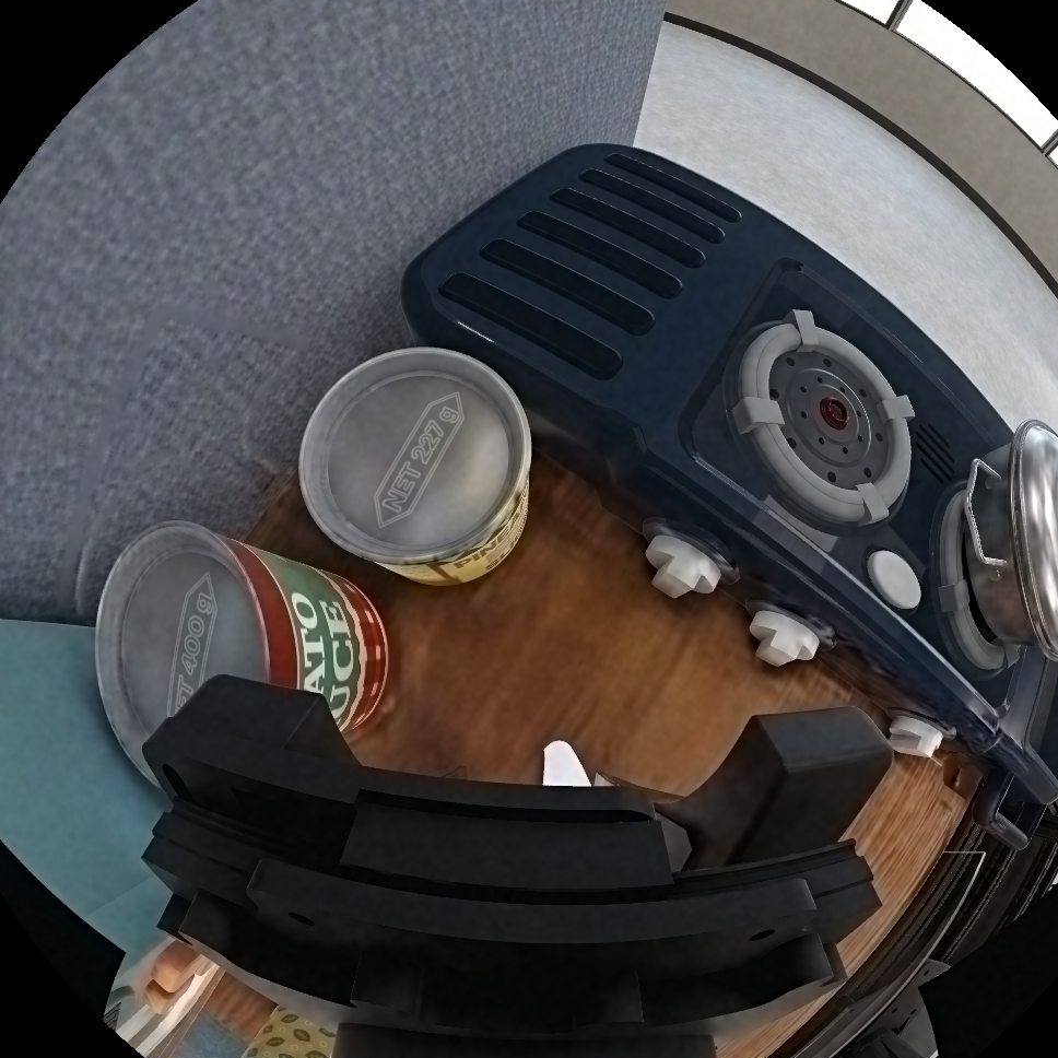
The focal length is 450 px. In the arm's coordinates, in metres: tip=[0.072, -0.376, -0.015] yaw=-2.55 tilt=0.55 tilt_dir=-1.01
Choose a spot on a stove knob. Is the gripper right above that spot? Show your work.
Stove knob: pixel (776, 633)
Where the gripper would land: (530, 775)
Error right in the picture ≈ 0.080 m
Error up in the picture ≈ 0.056 m
Picture right, in the arm's axes = (cos(yaw), sin(yaw)) = (cos(-2.55), sin(-2.55)) = (-0.830, -0.558)
Picture up, in the arm's axes = (-sin(yaw), cos(yaw)) = (0.558, -0.830)
Move = error right × picture right + error up × picture up = 0.080 × (-0.830, -0.558) + 0.056 × (0.558, -0.830) = (-0.035, -0.091) m
Goal = tip + move = (0.072, -0.376) + (-0.035, -0.091) = (0.037, -0.467) m
Distance to move = √((-0.035)² + (-0.091)²) = 0.097 m
Lined up (within 0.02 m)? 0.097 ≥ 0.02, so no
